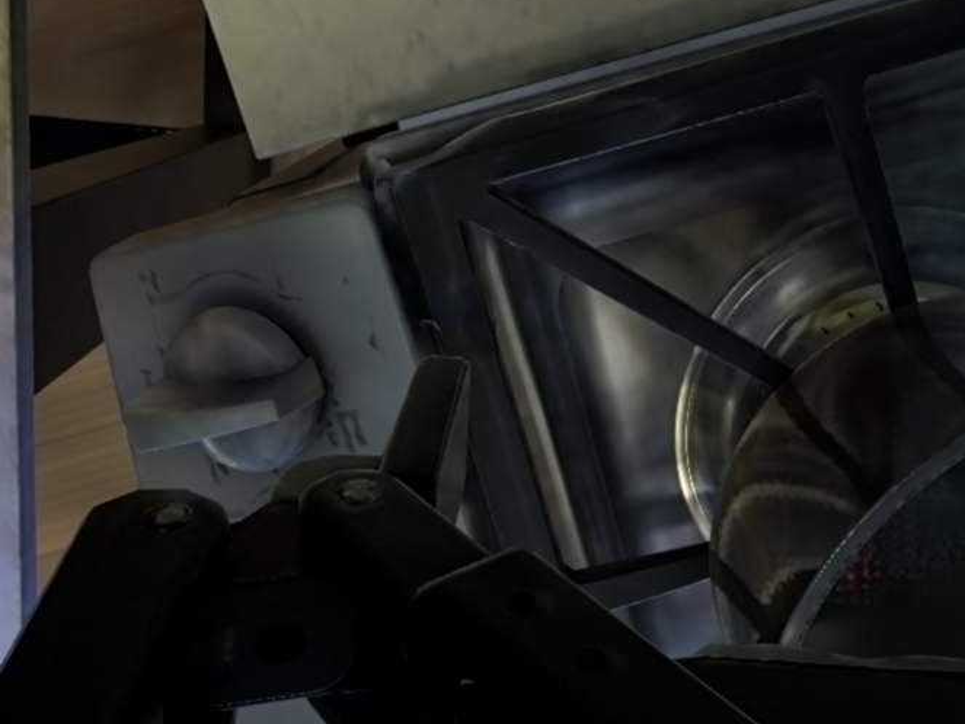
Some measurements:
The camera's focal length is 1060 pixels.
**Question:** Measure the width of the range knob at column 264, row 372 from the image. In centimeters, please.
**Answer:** 5.0

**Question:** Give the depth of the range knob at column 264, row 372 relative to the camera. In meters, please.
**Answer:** 0.316

